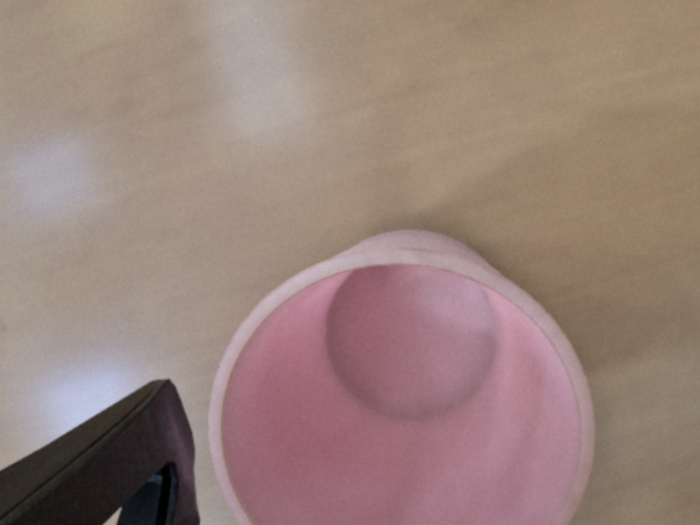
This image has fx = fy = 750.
Q1. Work out how far the pink cup at [412, 417] is from point [304, 274]. Roughly is fine.
A1. 4 inches

Q2. please estimate depth for point [359, 511]
Roughly is fine.
A2. 7 inches

Q3. Which of point [92, 524] or the pink cup at [412, 417] is the shorter distance from the camera?
A3. point [92, 524]

Q4. Can you tell how far point [475, 346] is from the camera? Roughly is fine.
A4. 9 inches

Q5. Estimate depth: point [469, 333]. Roughly is fine.
A5. 9 inches

Q6. Please tell me whether point [361, 442] or point [108, 444] is farther from the camera.
A6. point [361, 442]

Q7. What is the direct line distance between point [475, 346] and point [361, 442]? Roughly is fine.
A7. 2 inches

